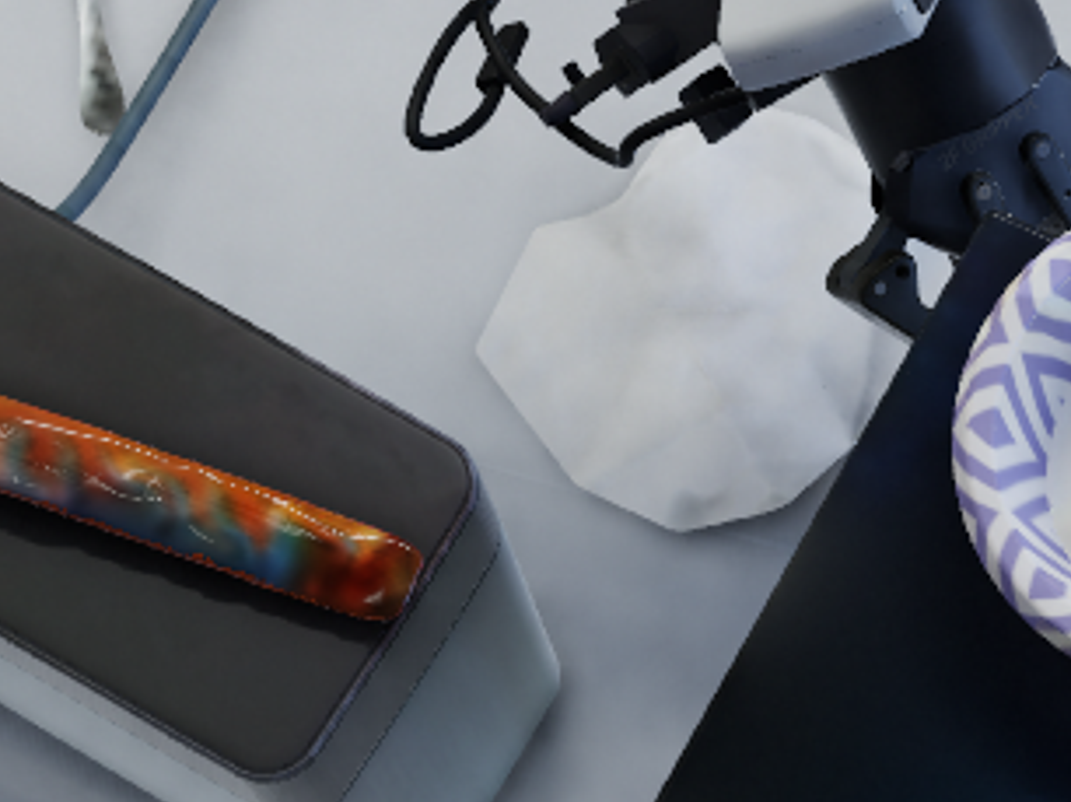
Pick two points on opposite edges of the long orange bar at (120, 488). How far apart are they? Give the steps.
Real size ≈ 3.1 cm
Endpoints: (105, 532), (137, 441)
Apparent size = √((137 − 105)² + (532 − 441)²) = 96 px
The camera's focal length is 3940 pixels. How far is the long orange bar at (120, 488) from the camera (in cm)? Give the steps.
Depth = focal length × real size ÷ apparent size = 3940 × 3.1 ÷ 96 = 127.2 cm
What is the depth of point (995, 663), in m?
1.100
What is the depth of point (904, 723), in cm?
109.7
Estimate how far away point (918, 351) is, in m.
1.129
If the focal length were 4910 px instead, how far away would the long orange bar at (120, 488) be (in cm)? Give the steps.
Depth = focal length × real size ÷ apparent size = 4910 × 3.1 ÷ 96 = 158.6 cm
